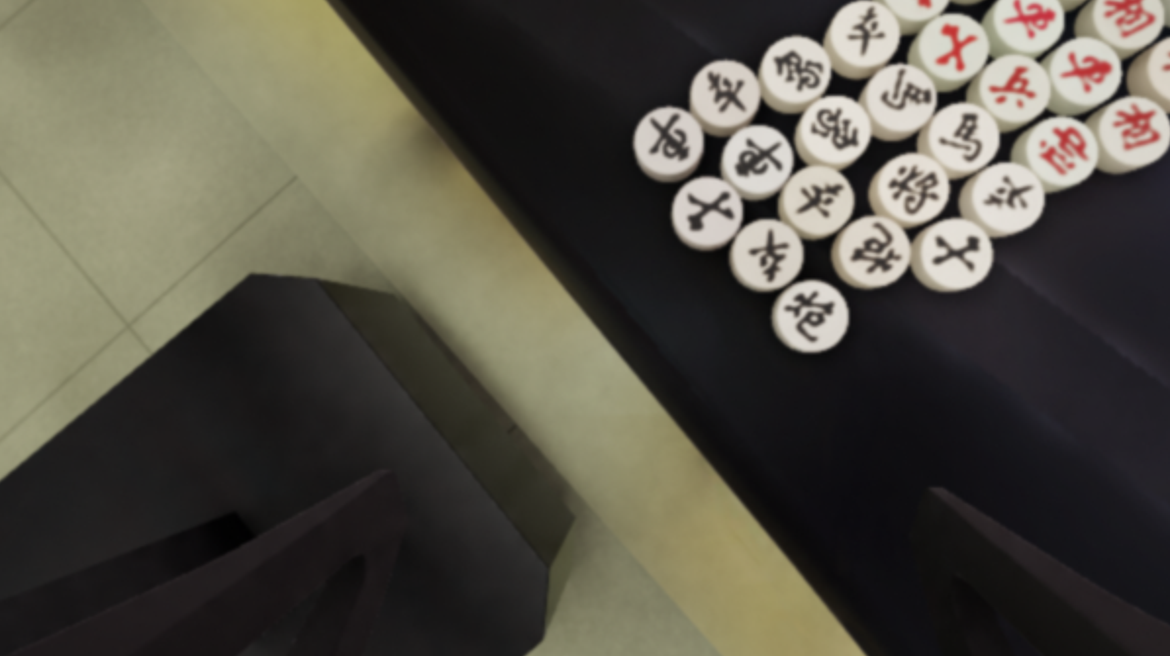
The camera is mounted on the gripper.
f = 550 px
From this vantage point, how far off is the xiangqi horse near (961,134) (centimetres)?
20.4 centimetres.
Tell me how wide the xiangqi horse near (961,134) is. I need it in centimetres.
2.7 centimetres.
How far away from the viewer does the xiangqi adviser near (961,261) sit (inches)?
7.9 inches.
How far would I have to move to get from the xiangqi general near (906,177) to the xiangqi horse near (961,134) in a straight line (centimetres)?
2.6 centimetres.
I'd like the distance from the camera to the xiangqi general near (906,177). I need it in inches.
8.0 inches.
